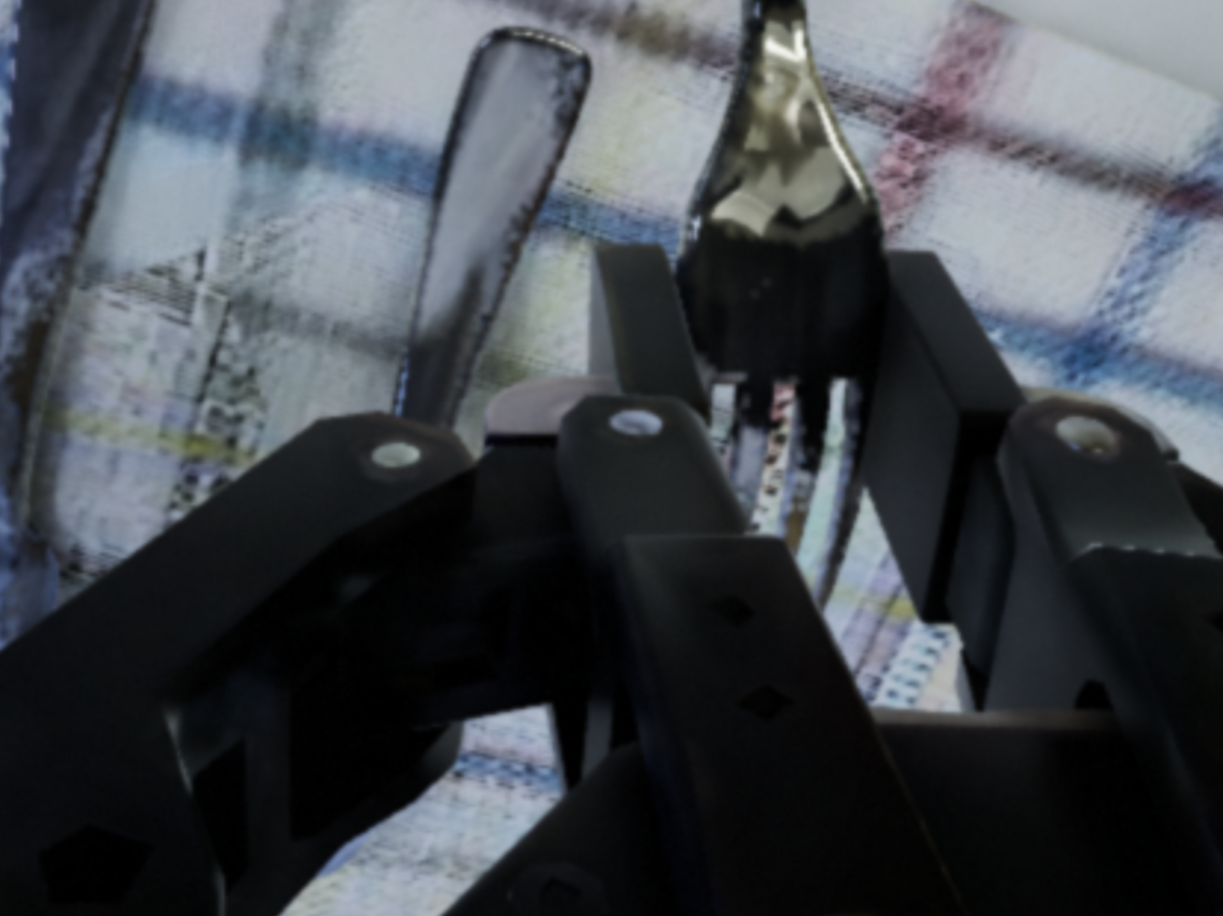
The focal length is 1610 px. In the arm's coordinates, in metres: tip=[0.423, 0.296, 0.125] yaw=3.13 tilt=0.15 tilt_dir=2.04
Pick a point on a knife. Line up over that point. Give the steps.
Knife: at (51, 152)
Where the gripper would land: (665, 71)
Error right in the picture: about -0.085 m
Error up in the picture: about -0.012 m
Picture right, in the arm's axes = (cos(yaw), sin(yaw)) = (cos(3.13), sin(3.13)) = (-1.000, 0.012)
Picture up, in the arm's axes = (-sin(yaw), cos(yaw)) = (-0.012, -1.000)
Move = error right * picture right + error up * picture up = -0.085 * (-1.000, 0.012) + (-0.012) * (-0.012, -1.000) = (0.085, 0.011) m
New position = tip + move = (0.423, 0.296) + (0.085, 0.011) = (0.508, 0.307) m
Length of the move = sqrt(0.085^2 + 0.011^2) = 0.086 m
Lined up before moving (within 0.02 m)? 0.086 >= 0.02, so no
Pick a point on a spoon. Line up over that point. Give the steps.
Spoon: at (524, 137)
Where the gripper would land: (665, 71)
Error right in the picture: about -0.020 m
Error up in the picture: about -0.009 m
Picture right, in the arm's axes = (cos(yaw), sin(yaw)) = (cos(3.13), sin(3.13)) = (-1.000, 0.012)
Picture up, in the arm's axes = (-sin(yaw), cos(yaw)) = (-0.012, -1.000)
Move = error right * picture right + error up * picture up = -0.020 * (-1.000, 0.012) + (-0.009) * (-0.012, -1.000) = (0.020, 0.009) m
New position = tip + move = (0.423, 0.296) + (0.020, 0.009) = (0.443, 0.305) m
Length of the move = sqrt(0.020^2 + 0.009^2) = 0.022 m
Lined up before moving (within 0.02 m)? 0.022 >= 0.02, so no
